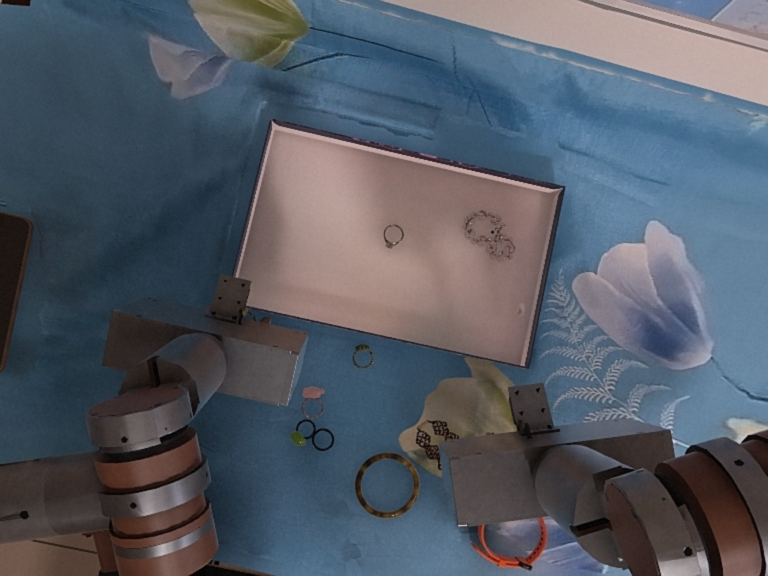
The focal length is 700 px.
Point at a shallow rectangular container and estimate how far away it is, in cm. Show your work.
Position in the image: (353, 281)
Edges: (248, 210), (546, 279)
Span in the image = √((546 - 248)² + (279 - 210)²) = 306 px
Actual span ≈ 31.6 cm
Distance = focal length × actual span / span in the image = 700 × 31.6 / 306 = 72.3 cm
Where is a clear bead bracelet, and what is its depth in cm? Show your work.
Position in the image: (509, 252)
Edges: (468, 215), (513, 252)
Span in the image = √((513 - 468)² + (252 - 215)²) = 58 px
Actual span ≈ 6.0 cm
Distance = focal length × actual span / span in the image = 700 × 6.0 / 58 = 72.4 cm
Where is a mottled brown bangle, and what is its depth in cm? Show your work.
Position in the image: (357, 482)
Edges: (364, 508), (410, 462)
Span in the image = √((410 - 364)² + (508 - 462)²) = 65 px
Actual span ≈ 6.4 cm
Distance = focal length × actual span / span in the image = 700 × 6.4 / 65 = 68.9 cm
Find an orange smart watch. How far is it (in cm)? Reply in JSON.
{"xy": [527, 562], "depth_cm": 69.0}
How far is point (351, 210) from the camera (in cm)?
72.5
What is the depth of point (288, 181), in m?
0.72
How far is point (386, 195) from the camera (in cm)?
72.9
